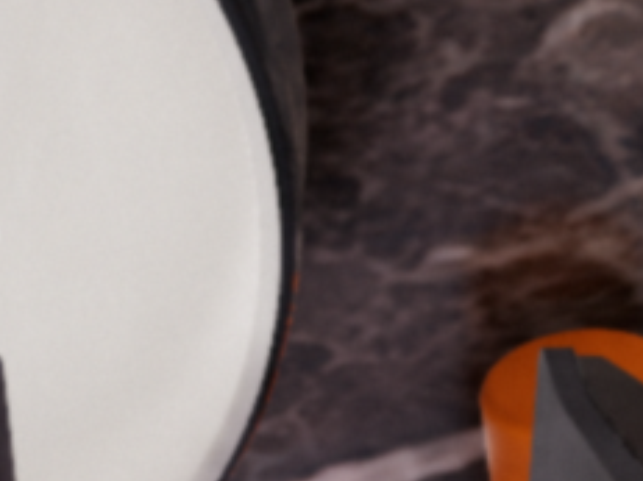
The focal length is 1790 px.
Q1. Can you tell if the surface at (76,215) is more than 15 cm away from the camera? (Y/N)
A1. Y

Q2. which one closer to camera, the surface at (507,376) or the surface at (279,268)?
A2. the surface at (279,268)

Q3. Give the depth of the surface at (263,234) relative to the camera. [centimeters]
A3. ~14.9 cm

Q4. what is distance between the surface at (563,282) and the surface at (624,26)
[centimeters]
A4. ~3.5 cm

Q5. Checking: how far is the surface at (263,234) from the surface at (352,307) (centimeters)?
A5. ~8.0 cm

